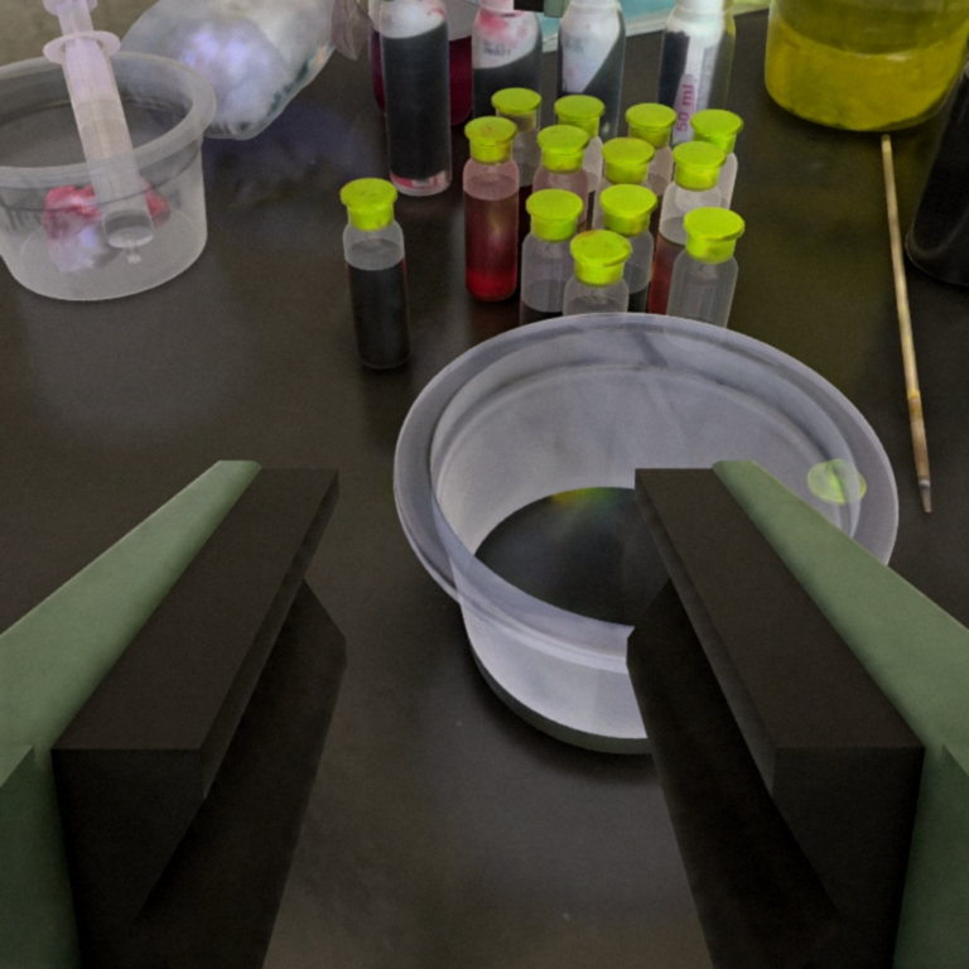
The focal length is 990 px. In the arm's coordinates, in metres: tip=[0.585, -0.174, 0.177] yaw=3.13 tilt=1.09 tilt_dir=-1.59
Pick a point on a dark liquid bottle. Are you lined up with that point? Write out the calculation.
Dark liquid bottle: at (424, 58)
Spot straight below the gripper: below the image
Error right in the image ≈ -0.021 m
Error up in the image ≈ 0.299 m
Image right, in the arm's axes = (cos(yaw), sin(yaw)) = (cos(3.13), sin(3.13)) = (-1.000, 0.012)
Image up, in the arm's axes = (-sin(yaw), cos(yaw)) = (-0.012, -1.000)
Move = error right × image right + error up × image up = -0.021 × (-1.000, 0.012) + 0.299 × (-0.012, -1.000) = (0.017, -0.299) m
New position = tip + move = (0.585, -0.174) + (0.017, -0.299) = (0.602, -0.473) m
Distance to move = √(0.017² + (-0.299)²) = 0.299 m
Lined up (within 0.02 m)? 0.299 ≥ 0.02, so no
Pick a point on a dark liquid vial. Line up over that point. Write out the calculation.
Dark liquid vial: at (386, 299)
Spot straight below the gripper: below the image
Error right in the image ≈ -0.029 m
Error up in the image ≈ 0.190 m
Image right, in the arm's axes = (cos(yaw), sin(yaw)) = (cos(3.13), sin(3.13)) = (-1.000, 0.012)
Image up, in the arm's axes = (-sin(yaw), cos(yaw)) = (-0.012, -1.000)
Move = error right × image right + error up × image up = -0.029 × (-1.000, 0.012) + 0.190 × (-0.012, -1.000) = (0.027, -0.190) m
New position = tip + move = (0.585, -0.174) + (0.027, -0.190) = (0.612, -0.364) m
Distance to move = √(0.027² + (-0.190)²) = 0.192 m
Already lined up (within 0.02 m)? 0.192 ≥ 0.02, so no
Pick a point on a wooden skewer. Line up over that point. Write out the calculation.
Wooden skewer: at (912, 376)
Spot straight below the gripper: below the image
Error right in the image ≈ 0.136 m
Error up in the image ≈ 0.181 m
Image right, in the arm's axes = (cos(yaw), sin(yaw)) = (cos(3.13), sin(3.13)) = (-1.000, 0.012)
Image up, in the arm's axes = (-sin(yaw), cos(yaw)) = (-0.012, -1.000)
Move = error right × image right + error up × image up = 0.136 × (-1.000, 0.012) + 0.181 × (-0.012, -1.000) = (-0.138, -0.179) m
New position = tip + move = (0.585, -0.174) + (-0.138, -0.179) = (0.447, -0.353) m
Distance to move = √((-0.138)² + (-0.179)²) = 0.226 m
Already lined up (within 0.02 m)? 0.226 ≥ 0.02, so no
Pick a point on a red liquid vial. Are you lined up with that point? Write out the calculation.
Red liquid vial: at (499, 193)
Spot straight below the gripper: below the image
Error right in the image ≈ 0.005 m
Error up in the image ≈ 0.227 m
Image right, in the arm's axes = (cos(yaw), sin(yaw)) = (cos(3.13), sin(3.13)) = (-1.000, 0.012)
Image up, in the arm's axes = (-sin(yaw), cos(yaw)) = (-0.012, -1.000)
Move = error right × image right + error up × image up = 0.005 × (-1.000, 0.012) + 0.227 × (-0.012, -1.000) = (-0.008, -0.227) m
New position = tip + move = (0.585, -0.174) + (-0.008, -0.227) = (0.577, -0.401) m
Distance to move = √((-0.008)² + (-0.227)²) = 0.227 m
Lined up (within 0.02 m)? 0.227 ≥ 0.02, so no
